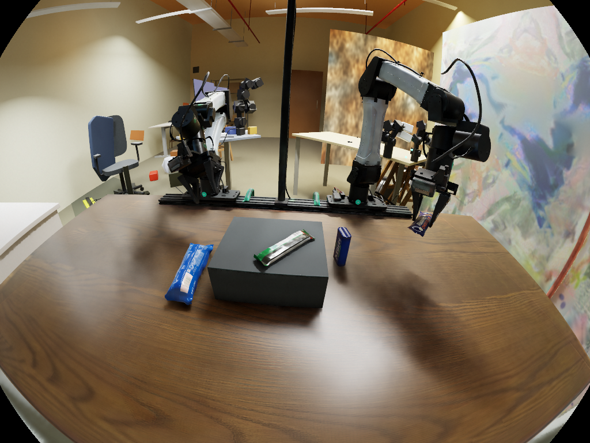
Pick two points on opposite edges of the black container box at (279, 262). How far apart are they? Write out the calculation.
Real span ~ 20.0 cm
Endpoints: (212, 258), (327, 265)
Span in the image = sqrt((327 - 212)**2 + (265 - 258)**2) = 115 px
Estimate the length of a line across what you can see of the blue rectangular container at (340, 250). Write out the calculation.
Real span ~ 8.9 cm
Endpoints: (338, 266), (345, 227)
Span in the image = sqrt((345 - 338)**2 + (266 - 227)**2) = 40 px
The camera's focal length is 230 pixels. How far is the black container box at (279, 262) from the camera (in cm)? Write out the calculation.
Distance from the camera = focal length * real span / span in the image = 230 * 20.0 / 115 = 40.0 cm
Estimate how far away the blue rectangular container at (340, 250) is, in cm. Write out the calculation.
Distance from the camera = focal length * real span / span in the image = 230 * 8.9 / 40 = 51.2 cm
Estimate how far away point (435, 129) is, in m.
0.379
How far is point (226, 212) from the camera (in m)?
0.712
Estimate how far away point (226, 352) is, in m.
0.310
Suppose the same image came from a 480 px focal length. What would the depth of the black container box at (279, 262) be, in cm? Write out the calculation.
Distance from the camera = focal length * real span / span in the image = 480 * 20.0 / 115 = 83.5 cm
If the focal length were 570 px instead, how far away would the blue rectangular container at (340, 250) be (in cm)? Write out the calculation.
Distance from the camera = focal length * real span / span in the image = 570 * 8.9 / 40 = 126.8 cm
